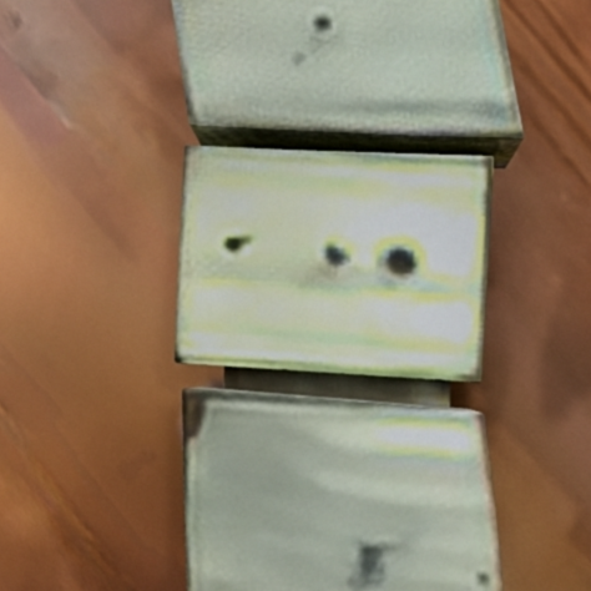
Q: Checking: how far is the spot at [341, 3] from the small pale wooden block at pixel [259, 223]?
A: The distance from the spot at [341, 3] to the small pale wooden block at pixel [259, 223] is 4.8cm.
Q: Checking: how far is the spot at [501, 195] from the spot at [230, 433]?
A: The distance from the spot at [501, 195] to the spot at [230, 433] is 11.0cm.
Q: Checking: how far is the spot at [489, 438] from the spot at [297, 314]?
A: The distance from the spot at [489, 438] to the spot at [297, 314] is 7.9cm.
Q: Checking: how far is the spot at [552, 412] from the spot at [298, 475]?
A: The distance from the spot at [552, 412] to the spot at [298, 475] is 8.9cm.
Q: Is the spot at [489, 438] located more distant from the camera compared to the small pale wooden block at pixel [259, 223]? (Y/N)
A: Y
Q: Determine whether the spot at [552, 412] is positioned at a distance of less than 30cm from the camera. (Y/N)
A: Y
